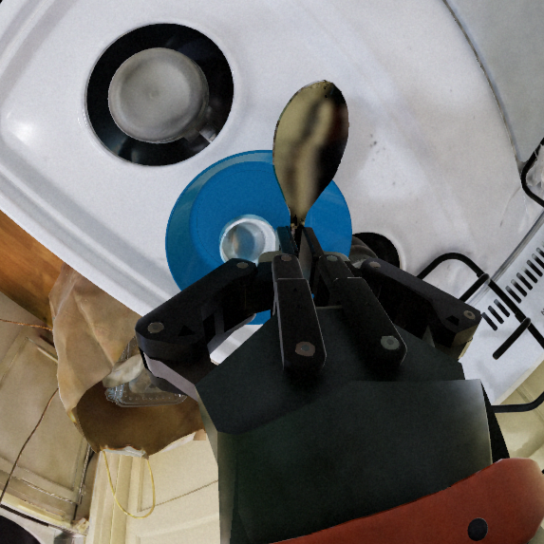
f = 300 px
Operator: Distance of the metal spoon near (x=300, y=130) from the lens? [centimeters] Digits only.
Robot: 14.0
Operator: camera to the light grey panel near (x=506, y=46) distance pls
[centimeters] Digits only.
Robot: 14.8
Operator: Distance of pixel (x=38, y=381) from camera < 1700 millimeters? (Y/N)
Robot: Y
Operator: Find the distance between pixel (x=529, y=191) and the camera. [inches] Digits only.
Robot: 9.5
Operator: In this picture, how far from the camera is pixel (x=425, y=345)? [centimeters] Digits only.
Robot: 9.1
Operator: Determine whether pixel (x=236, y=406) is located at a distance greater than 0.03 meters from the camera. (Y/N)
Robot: Y
